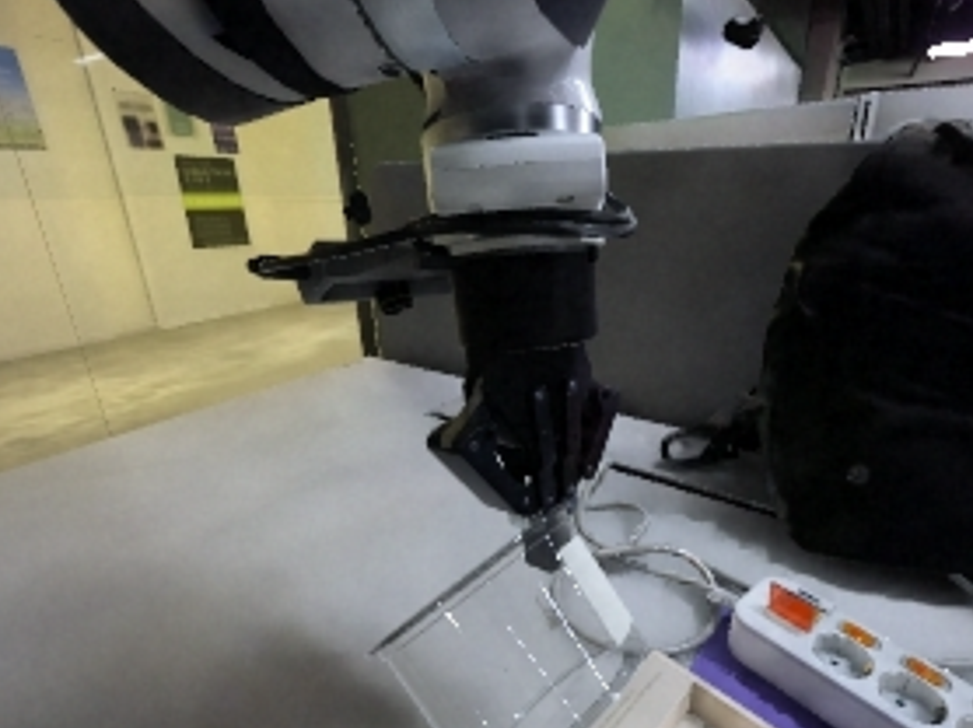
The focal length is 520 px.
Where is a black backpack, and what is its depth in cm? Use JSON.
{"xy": [929, 341], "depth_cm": 45.8}
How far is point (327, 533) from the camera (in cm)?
56.5
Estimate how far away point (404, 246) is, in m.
0.274
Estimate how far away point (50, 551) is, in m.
0.537
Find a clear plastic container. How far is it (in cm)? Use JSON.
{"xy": [488, 687], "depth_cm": 19.9}
